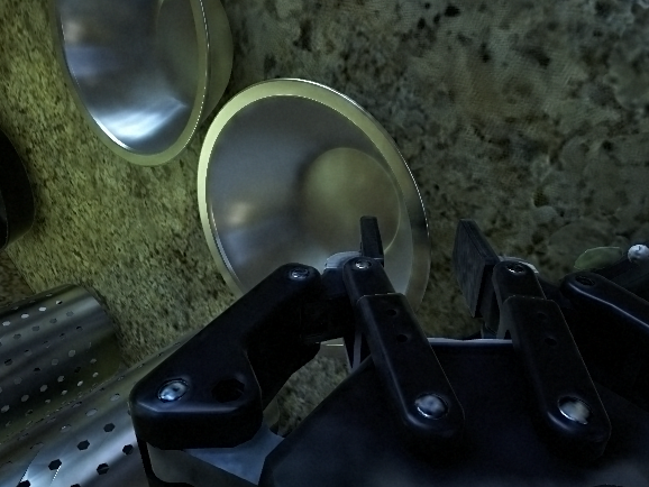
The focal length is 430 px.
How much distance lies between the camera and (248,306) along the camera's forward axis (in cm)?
10.7

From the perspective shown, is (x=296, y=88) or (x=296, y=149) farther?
(x=296, y=149)

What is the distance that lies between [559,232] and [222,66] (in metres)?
0.193

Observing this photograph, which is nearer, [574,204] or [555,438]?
[555,438]

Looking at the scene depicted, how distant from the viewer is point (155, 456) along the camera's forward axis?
0.084m

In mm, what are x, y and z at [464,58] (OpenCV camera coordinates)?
(63, -83, 183)

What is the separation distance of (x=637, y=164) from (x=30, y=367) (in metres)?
0.491

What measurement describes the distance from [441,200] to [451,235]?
19mm

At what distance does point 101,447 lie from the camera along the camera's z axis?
0.876 ft

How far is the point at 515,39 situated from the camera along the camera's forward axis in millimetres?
168

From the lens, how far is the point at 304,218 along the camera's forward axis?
26.9 cm

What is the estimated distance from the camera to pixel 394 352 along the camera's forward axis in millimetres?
85

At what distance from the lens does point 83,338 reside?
454mm

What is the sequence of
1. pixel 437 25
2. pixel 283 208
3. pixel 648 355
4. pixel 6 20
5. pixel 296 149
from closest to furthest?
pixel 648 355
pixel 437 25
pixel 296 149
pixel 283 208
pixel 6 20

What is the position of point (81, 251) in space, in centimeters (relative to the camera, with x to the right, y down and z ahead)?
(-24.9, 0.8, 46.7)

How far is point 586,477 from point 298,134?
201 mm

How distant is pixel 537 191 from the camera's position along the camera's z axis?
18.3 cm
